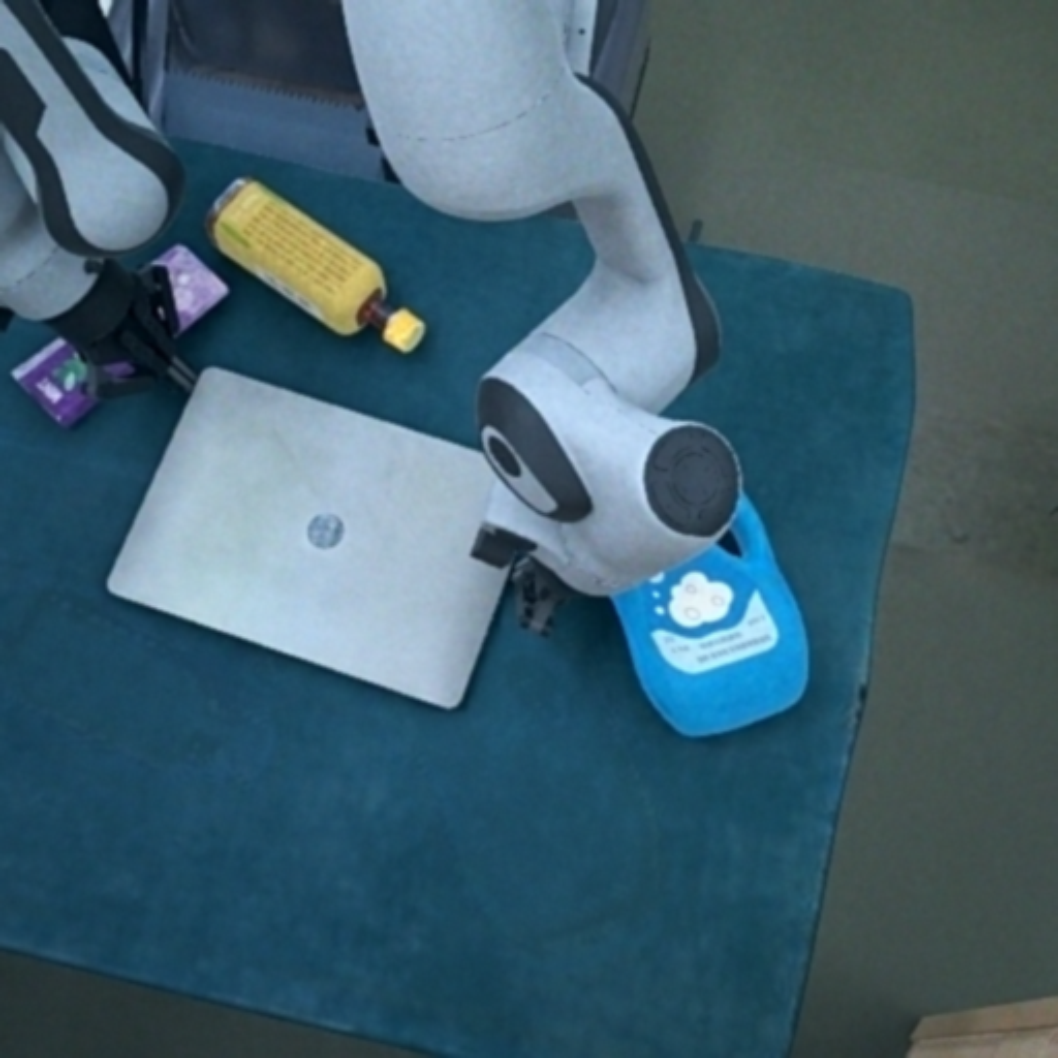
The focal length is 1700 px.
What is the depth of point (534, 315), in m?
1.454
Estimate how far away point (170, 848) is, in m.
1.310
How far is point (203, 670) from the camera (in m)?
1.356
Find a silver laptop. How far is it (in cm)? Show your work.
Pixel: (389, 511)
Edge pixels: (155, 475), (502, 594)
Apparent span = √((502 - 155)² + (594 - 475)²) = 367 px
Actual span ≈ 30.4 cm
Distance from the camera = focal length × actual span / apparent span = 1700 × 30.4 / 367 = 140.8 cm
